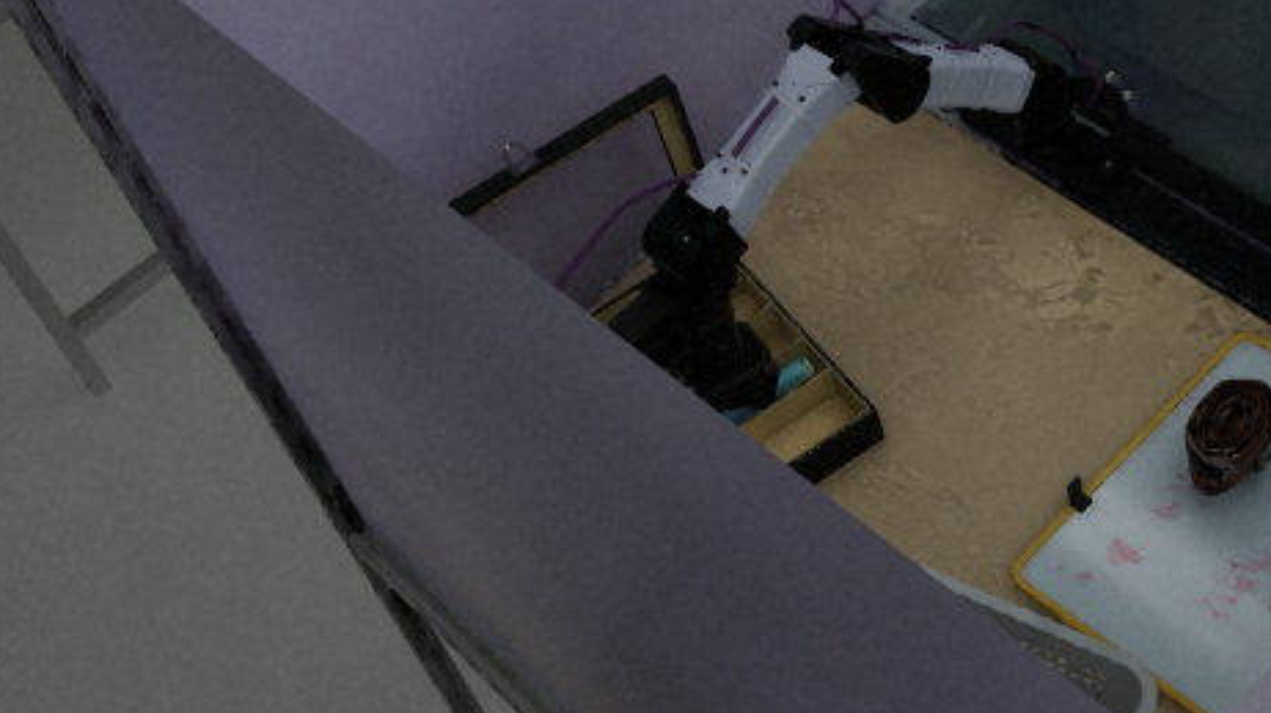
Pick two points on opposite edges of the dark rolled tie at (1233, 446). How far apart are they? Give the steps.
True span ≈ 9.8 cm
Endpoints: (1233, 380), (1233, 486)
Span in the image = 486 − 380 = 106 px
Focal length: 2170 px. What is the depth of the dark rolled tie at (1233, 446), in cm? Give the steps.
Distance from the camera = focal length × true span / span in the image = 2170 × 9.8 / 106 = 200.6 cm
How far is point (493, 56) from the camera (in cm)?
209.5
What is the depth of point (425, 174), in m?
2.089
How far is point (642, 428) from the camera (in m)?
1.187
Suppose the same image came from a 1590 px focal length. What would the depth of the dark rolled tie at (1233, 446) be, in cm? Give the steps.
Distance from the camera = focal length × true span / span in the image = 1590 × 9.8 / 106 = 147.0 cm
